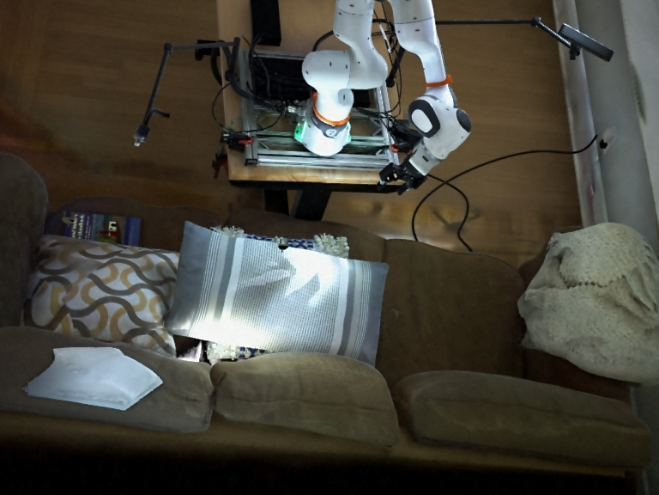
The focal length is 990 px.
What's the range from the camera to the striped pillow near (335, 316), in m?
Along the camera's viewing axis, the striped pillow near (335, 316) is 2.95 metres out.

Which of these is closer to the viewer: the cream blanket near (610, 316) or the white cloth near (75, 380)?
Out of the cream blanket near (610, 316) and the white cloth near (75, 380), closest to the camera is the white cloth.

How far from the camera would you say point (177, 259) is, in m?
Relative to the camera, point (177, 259) sits at a depth of 3.12 metres.

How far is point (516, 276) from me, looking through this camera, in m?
The distance from the camera to point (516, 276) comes out to 3.45 metres.

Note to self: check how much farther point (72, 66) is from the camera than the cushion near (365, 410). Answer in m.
Relative to the cushion near (365, 410), point (72, 66) is further back by 1.47 metres.

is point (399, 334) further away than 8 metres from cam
No

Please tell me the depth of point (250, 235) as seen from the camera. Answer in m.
Relative to the camera, point (250, 235) sits at a depth of 3.19 metres.

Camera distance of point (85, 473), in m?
The z-distance from the camera to point (85, 473) is 2.84 metres.

